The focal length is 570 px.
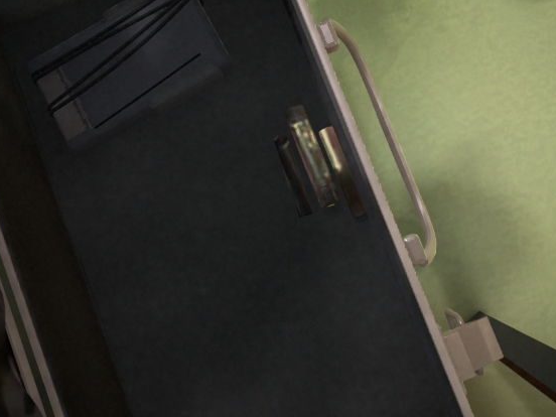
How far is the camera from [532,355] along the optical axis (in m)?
0.684

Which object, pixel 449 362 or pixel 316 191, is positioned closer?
pixel 449 362

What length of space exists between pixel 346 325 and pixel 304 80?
120mm

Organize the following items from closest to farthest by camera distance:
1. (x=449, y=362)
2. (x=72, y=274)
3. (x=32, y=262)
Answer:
(x=449, y=362), (x=32, y=262), (x=72, y=274)

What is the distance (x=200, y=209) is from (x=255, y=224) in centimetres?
2.8

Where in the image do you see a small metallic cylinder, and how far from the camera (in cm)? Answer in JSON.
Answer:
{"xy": [297, 115], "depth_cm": 26.7}

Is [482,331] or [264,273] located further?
[264,273]

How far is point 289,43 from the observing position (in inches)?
10.93

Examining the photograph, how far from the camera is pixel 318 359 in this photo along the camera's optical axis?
268 millimetres

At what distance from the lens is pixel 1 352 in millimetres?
220

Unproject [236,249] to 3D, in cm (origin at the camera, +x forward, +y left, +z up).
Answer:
(27.5, 2.0, -2.0)

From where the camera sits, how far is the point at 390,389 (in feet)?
0.864

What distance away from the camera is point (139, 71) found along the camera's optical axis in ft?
0.888

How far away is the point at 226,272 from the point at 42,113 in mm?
124

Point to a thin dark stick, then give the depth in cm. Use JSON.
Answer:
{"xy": [291, 176], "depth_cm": 26.9}

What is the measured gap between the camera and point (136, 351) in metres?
0.277

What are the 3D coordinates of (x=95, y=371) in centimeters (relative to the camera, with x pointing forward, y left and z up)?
(25.3, 8.1, -7.2)

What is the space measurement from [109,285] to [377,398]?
14.0 cm

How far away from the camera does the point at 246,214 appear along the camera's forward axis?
10.86 inches

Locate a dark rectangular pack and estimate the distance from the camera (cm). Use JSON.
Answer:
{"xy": [92, 84], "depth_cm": 27.1}
